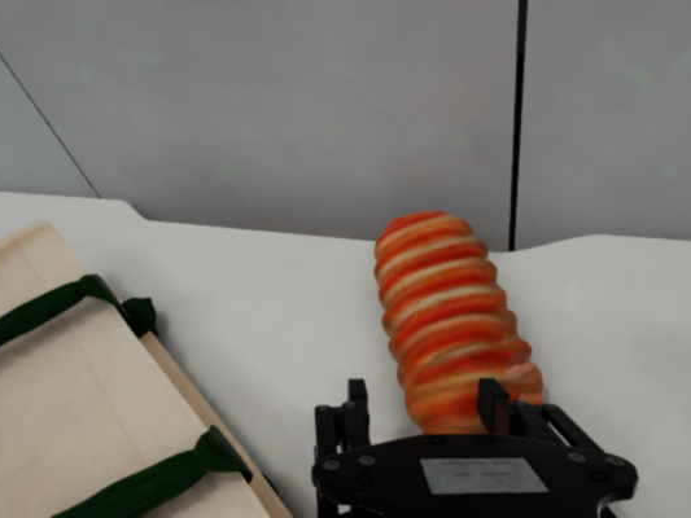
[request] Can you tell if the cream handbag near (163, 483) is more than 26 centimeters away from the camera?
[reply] no
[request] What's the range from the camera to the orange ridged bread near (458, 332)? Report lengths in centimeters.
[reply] about 22.2 centimeters
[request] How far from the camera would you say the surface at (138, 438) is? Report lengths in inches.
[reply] about 7.6 inches
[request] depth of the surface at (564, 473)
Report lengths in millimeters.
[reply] about 125 millimeters
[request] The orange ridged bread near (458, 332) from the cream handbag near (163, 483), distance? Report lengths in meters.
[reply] about 0.139 meters
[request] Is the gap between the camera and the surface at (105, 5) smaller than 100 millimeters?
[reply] no
